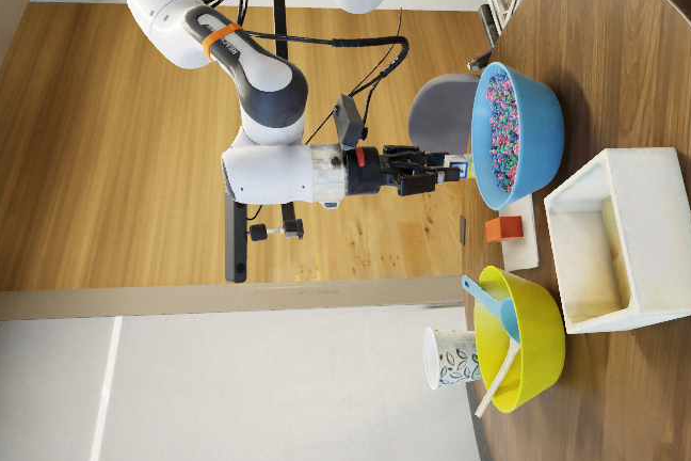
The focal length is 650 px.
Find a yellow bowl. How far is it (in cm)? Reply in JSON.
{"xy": [533, 358], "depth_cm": 71.1}
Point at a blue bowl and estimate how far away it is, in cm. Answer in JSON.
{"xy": [533, 126], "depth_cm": 69.2}
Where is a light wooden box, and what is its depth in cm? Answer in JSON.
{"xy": [626, 238], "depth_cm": 49.6}
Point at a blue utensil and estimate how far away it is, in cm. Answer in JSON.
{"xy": [501, 311], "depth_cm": 80.7}
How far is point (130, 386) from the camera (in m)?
2.229
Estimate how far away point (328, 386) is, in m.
2.292
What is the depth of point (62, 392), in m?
2.196
